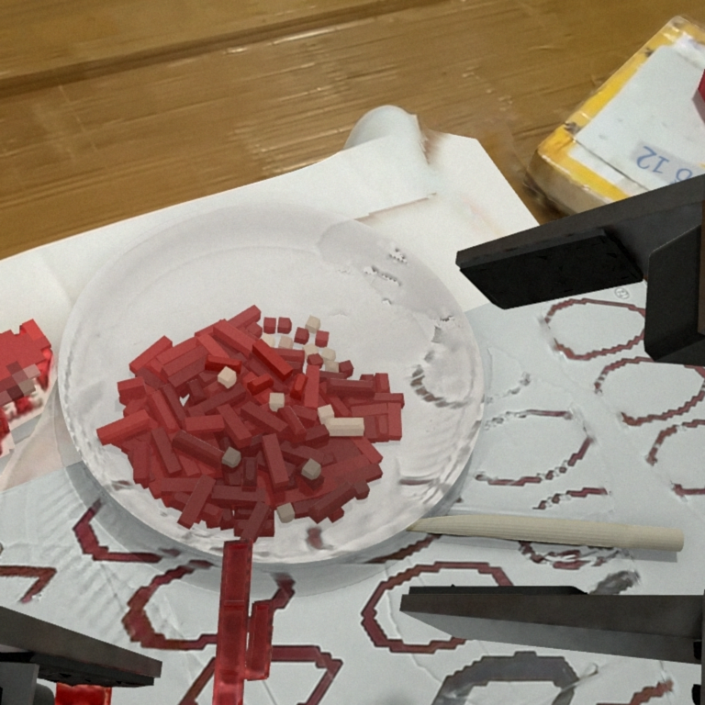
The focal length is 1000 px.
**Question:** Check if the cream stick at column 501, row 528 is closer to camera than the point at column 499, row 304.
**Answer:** No

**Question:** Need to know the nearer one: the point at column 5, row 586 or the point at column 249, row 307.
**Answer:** The point at column 5, row 586

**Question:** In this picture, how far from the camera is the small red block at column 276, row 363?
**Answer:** ~0.421 meters

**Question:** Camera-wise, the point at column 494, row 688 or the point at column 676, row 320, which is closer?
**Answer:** The point at column 676, row 320

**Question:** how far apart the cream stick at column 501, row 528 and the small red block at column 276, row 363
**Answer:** ~0.115 meters

